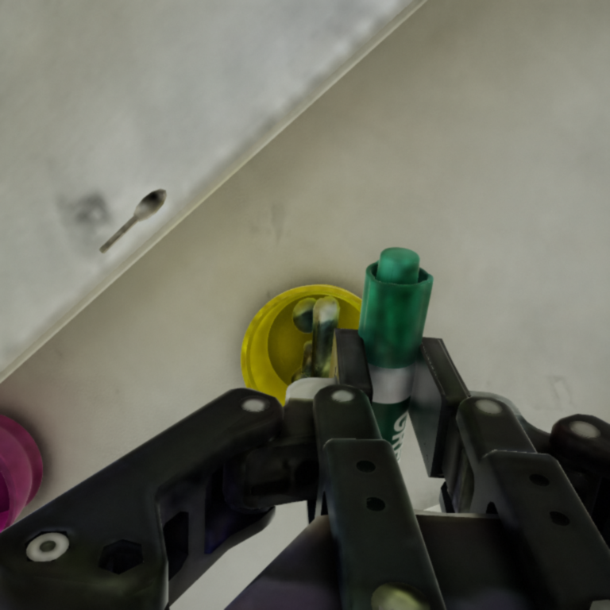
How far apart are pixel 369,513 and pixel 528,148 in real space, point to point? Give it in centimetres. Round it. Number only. 21
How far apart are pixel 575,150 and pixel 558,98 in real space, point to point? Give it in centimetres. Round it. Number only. 2
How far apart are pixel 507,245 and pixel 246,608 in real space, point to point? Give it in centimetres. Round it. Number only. 21
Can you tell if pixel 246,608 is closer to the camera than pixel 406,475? yes
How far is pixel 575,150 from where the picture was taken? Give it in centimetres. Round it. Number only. 25
